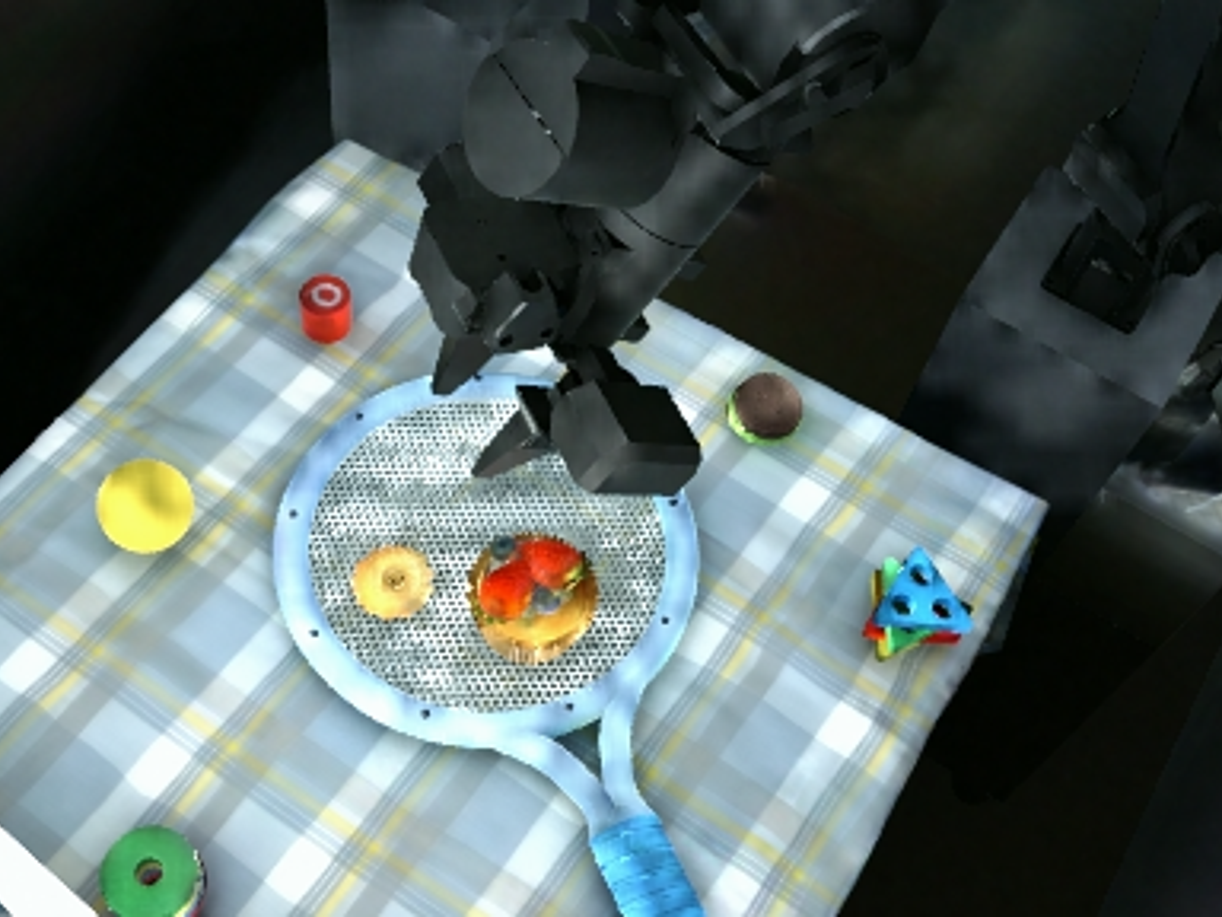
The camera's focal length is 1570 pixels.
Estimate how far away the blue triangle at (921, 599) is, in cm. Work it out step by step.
Real span ~ 4.7 cm
Edges: (893, 582), (970, 629)
Span in pixels = sqrt((970 - 893)**2 + (629 - 582)**2) = 90 px
Distance from the camera = focal length * real span / span in pixels = 1570 * 4.7 / 90 = 82.0 cm
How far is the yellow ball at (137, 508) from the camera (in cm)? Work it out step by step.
Real span ~ 4.8 cm
Edges: (102, 526), (187, 484)
Span in pixels = sqrt((187 - 102)**2 + (526 - 484)**2) = 95 px
Distance from the camera = focal length * real span / span in pixels = 1570 * 4.8 / 95 = 79.3 cm
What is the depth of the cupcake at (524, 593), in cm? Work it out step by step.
Real span ~ 6.7 cm
Edges: (471, 567), (588, 625)
Span in pixels = sqrt((588 - 471)**2 + (625 - 567)**2) = 131 px
Distance from the camera = focal length * real span / span in pixels = 1570 * 6.7 / 131 = 80.3 cm
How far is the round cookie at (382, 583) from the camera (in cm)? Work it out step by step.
Real span ~ 4.2 cm
Edges: (353, 588), (432, 575)
Span in pixels = sqrt((432 - 353)**2 + (588 - 575)**2) = 80 px
Distance from the camera = focal length * real span / span in pixels = 1570 * 4.2 / 80 = 82.4 cm
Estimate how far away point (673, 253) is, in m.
0.644
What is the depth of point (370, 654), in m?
0.825
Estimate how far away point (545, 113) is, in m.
0.559
